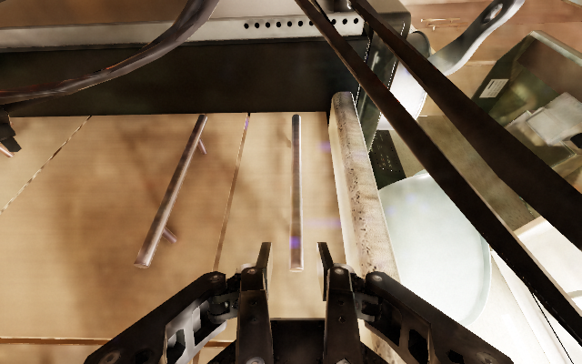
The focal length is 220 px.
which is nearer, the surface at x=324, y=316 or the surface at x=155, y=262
The surface at x=324, y=316 sits closer.
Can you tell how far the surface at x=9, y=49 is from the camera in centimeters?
I'd estimate 31.2 centimetres.
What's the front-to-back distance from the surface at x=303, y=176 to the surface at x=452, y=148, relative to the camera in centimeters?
Close to 80.3 centimetres.
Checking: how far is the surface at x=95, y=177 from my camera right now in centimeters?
I'd estimate 29.4 centimetres.
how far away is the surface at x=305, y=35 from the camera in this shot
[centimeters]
I'd estimate 28.7 centimetres.
